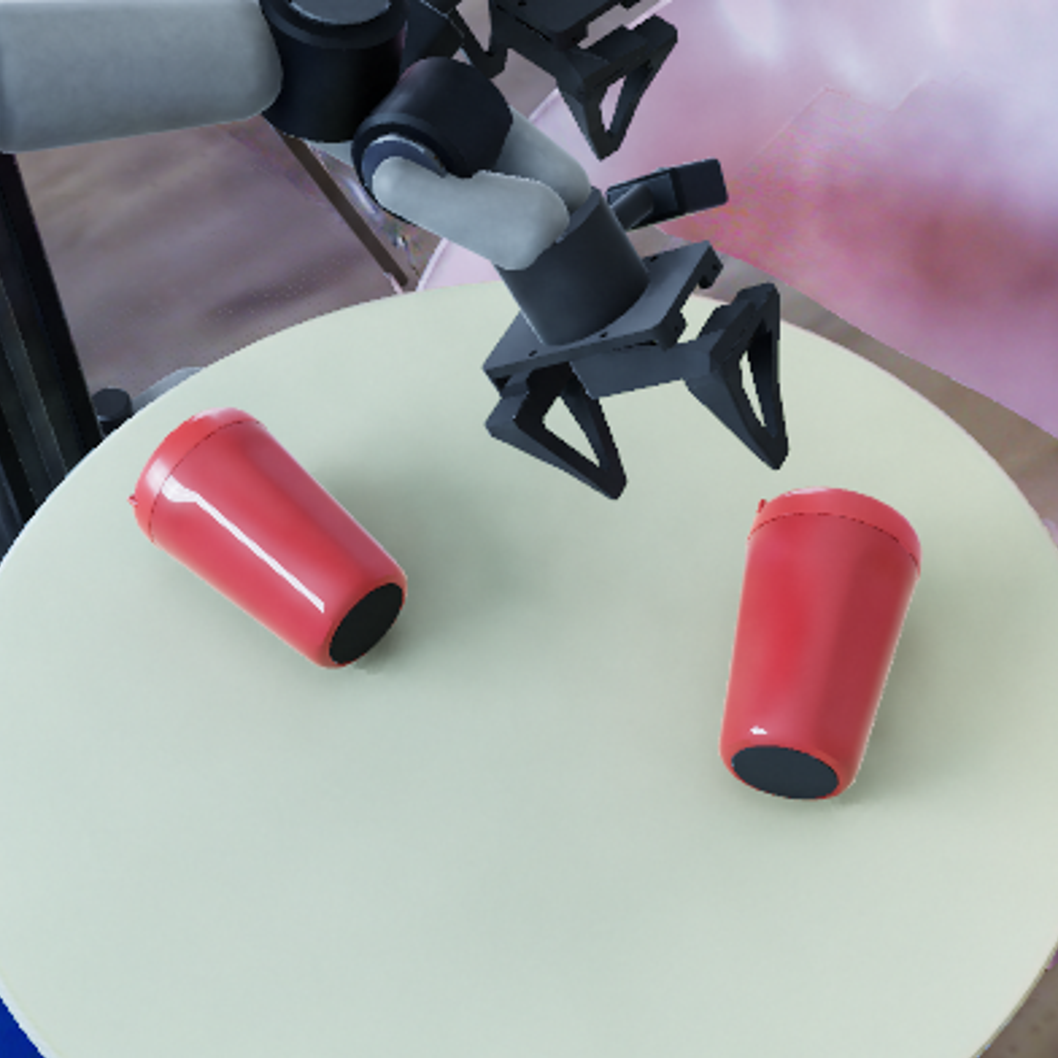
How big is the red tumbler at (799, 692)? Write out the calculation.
True size ≈ 13.8 cm
Edge pixels: (774, 795), (843, 518)
Size in the image = sqrt((843 - 774)^2 + (795 - 518)^2) = 285 px
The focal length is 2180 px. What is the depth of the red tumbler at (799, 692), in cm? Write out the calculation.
Depth = focal length * true size / size in the image = 2180 * 13.8 / 285 = 105.6 cm
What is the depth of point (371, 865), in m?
1.07
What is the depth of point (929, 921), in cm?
102.6
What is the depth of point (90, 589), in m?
1.20
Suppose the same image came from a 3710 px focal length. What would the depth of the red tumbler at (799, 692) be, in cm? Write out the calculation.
Depth = focal length * true size / size in the image = 3710 * 13.8 / 285 = 179.6 cm
